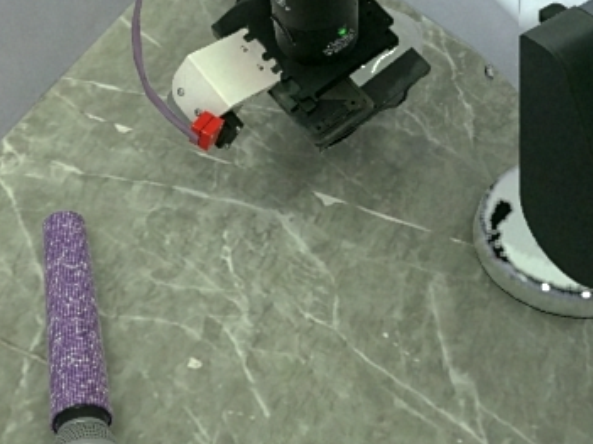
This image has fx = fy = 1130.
Looking at the spot at pixel (16,429) and the spot at pixel (585,63), what sits nearer the lens is the spot at pixel (585,63).
The direct distance between the purple rhinestone microphone at pixel (70,276) and the spot at pixel (80,385) works out to 10 centimeters.
The purple rhinestone microphone at pixel (70,276) lies at roughly 81 centimeters from the camera.
The spot at pixel (90,85) appears at a camera distance of 100 centimeters.
